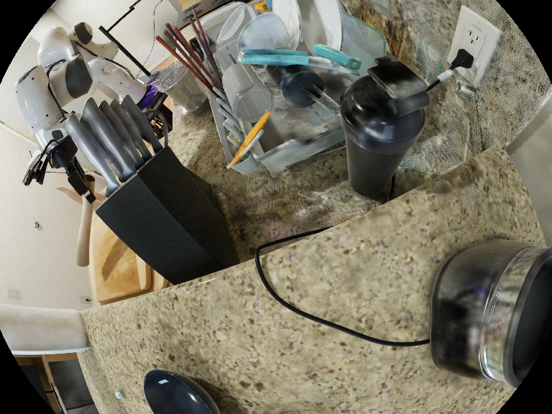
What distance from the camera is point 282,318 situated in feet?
0.715

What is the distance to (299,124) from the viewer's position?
15.53 inches

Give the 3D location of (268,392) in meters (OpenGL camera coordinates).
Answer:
(-0.010, -0.236, -0.192)

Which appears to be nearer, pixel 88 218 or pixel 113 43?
pixel 88 218

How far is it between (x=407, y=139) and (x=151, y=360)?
1.594 feet

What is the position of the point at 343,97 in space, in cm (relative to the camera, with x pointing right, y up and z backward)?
(6.8, 11.0, -18.1)

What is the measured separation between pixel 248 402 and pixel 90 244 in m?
0.714

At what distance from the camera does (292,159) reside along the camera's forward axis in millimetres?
356

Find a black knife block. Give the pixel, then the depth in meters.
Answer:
(175,231), 0.268 meters

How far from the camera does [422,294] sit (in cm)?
17.6

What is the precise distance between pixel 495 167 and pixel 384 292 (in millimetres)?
245

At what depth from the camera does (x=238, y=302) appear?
0.239 metres

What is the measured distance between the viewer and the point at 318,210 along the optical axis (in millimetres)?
356

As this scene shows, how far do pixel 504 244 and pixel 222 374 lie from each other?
0.371m

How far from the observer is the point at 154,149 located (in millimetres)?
286

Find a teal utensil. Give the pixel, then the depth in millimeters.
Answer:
(348, 61), 267 millimeters

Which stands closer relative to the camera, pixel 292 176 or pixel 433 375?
pixel 433 375

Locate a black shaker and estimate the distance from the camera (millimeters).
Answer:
(379, 103), 152 millimeters

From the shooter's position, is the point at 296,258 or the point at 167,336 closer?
the point at 296,258

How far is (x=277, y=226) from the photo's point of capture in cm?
37.1
